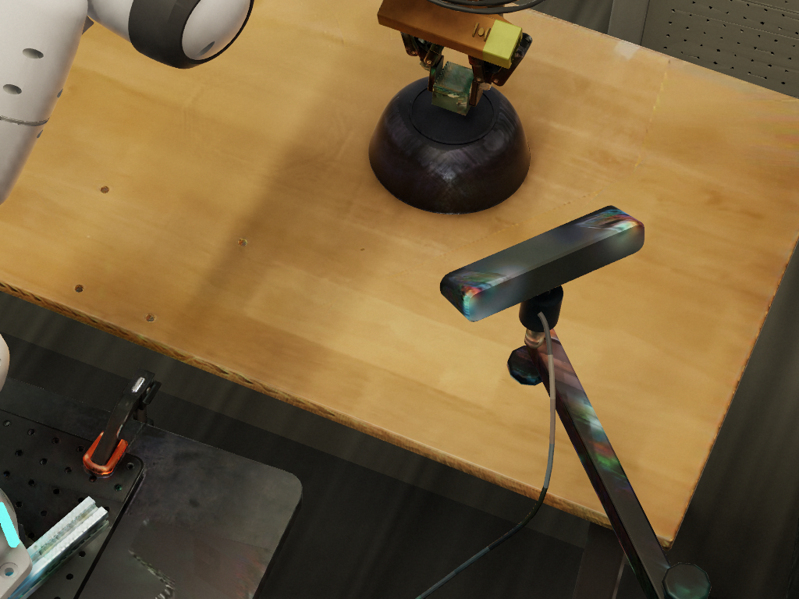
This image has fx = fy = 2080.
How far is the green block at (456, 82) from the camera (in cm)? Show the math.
True size: about 4.7 cm
Opposite edges: (447, 109), (462, 65)
Size in pixels = sqrt((462 - 447)^2 + (109 - 65)^2) = 46 px
Depth = focal length * true size / size in pixels = 2080 * 4.7 / 46 = 212.5 cm
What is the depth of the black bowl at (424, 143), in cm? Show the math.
True size: about 16.8 cm
Opposite edges: (371, 135), (530, 159)
Size in pixels = sqrt((530 - 371)^2 + (159 - 135)^2) = 161 px
Depth = focal length * true size / size in pixels = 2080 * 16.8 / 161 = 217.0 cm
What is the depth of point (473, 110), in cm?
216.0
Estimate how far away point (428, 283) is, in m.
2.100
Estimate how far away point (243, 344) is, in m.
2.041
